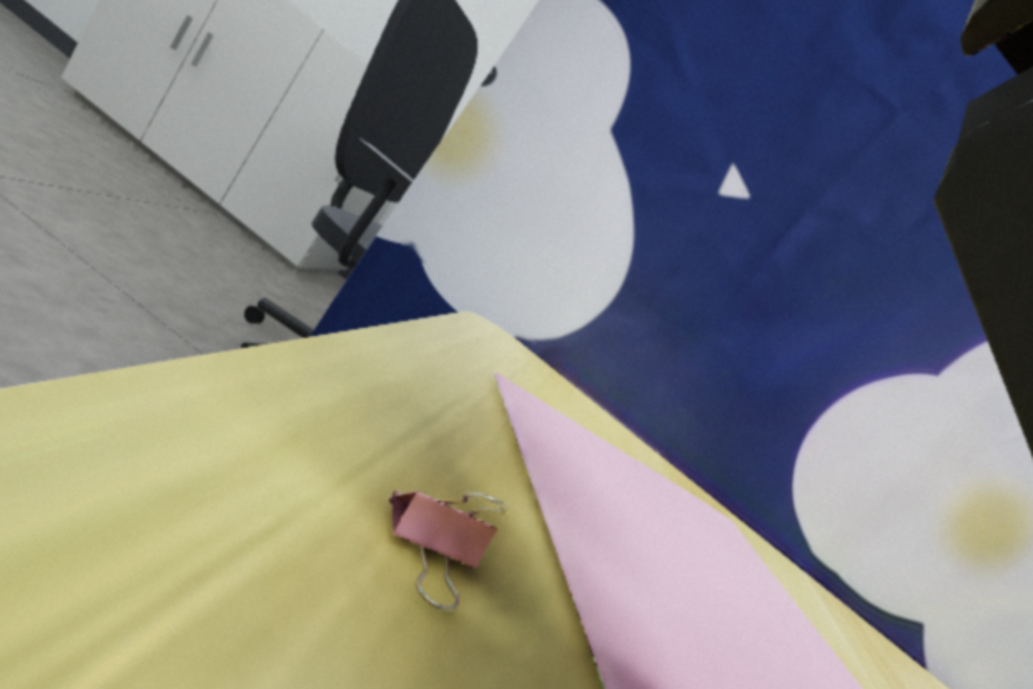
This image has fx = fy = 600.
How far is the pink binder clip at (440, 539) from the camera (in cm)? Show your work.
True size ≈ 2.6 cm
Endpoints: (392, 513), (479, 560)
Apparent size = √((479 - 392)² + (560 - 513)²) = 99 px
Depth = focal length × true size / apparent size = 600 × 2.6 / 99 = 15.8 cm
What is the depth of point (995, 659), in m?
0.472
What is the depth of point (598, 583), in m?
0.199
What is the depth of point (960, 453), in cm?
43.8
